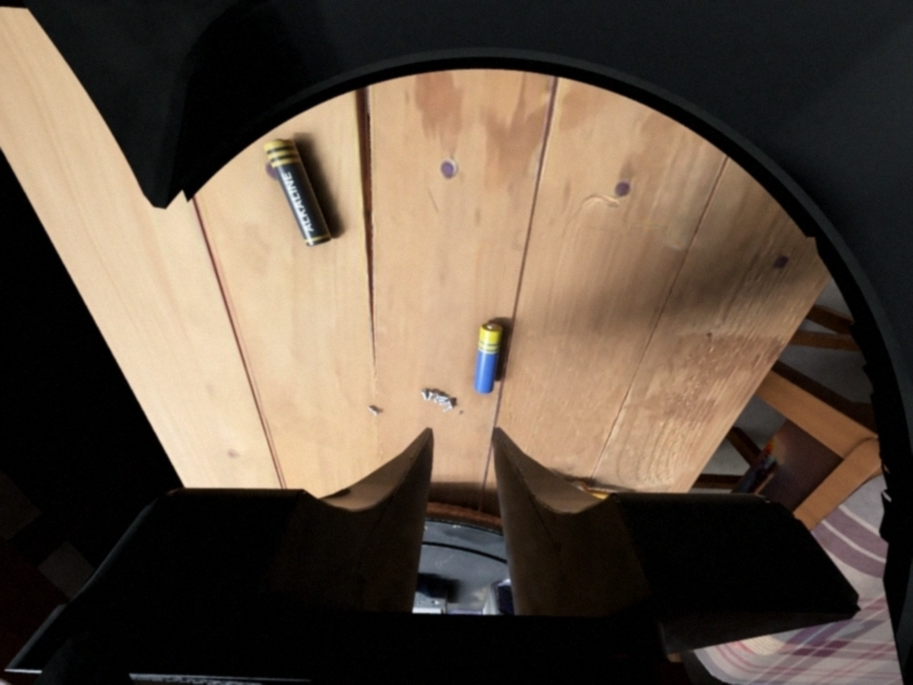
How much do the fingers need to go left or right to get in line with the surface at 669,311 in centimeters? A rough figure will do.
right 13 cm

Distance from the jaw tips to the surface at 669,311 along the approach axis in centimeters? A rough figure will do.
8 cm

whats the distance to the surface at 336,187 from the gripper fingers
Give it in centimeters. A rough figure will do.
14 cm

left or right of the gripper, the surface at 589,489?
right

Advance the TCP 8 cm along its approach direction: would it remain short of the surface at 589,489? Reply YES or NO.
NO

